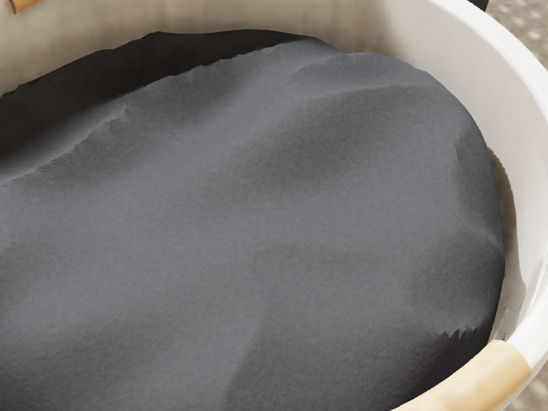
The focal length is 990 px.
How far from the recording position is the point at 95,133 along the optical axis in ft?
1.871

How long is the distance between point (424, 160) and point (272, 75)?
0.387 ft

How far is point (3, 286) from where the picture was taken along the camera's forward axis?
0.505 metres

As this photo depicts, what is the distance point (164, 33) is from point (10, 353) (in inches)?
10.58

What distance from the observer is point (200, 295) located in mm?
504

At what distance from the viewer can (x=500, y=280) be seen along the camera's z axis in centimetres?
55.5

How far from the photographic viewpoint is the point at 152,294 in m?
0.503

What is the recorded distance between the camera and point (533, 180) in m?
0.588

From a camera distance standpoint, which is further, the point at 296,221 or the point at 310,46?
the point at 310,46

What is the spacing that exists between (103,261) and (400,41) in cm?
27.6

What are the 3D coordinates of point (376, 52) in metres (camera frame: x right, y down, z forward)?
(0.072, -0.108, 0.697)

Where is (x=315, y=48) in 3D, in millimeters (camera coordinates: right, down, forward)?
(27, -104, 656)

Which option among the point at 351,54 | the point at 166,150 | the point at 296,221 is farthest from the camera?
the point at 351,54

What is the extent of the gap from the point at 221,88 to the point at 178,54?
2.46 inches

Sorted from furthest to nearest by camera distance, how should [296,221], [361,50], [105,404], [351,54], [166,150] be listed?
[361,50] > [351,54] > [166,150] > [296,221] > [105,404]

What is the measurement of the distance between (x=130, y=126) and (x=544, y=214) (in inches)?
9.69

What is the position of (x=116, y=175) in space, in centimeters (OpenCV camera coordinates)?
(-9.1, -1.8, 57.1)

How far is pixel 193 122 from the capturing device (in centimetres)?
60.6

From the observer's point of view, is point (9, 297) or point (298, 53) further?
point (298, 53)

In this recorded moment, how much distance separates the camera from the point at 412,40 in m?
0.670

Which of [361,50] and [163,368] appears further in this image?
[361,50]

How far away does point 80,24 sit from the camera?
0.685m

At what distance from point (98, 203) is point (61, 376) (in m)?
0.111
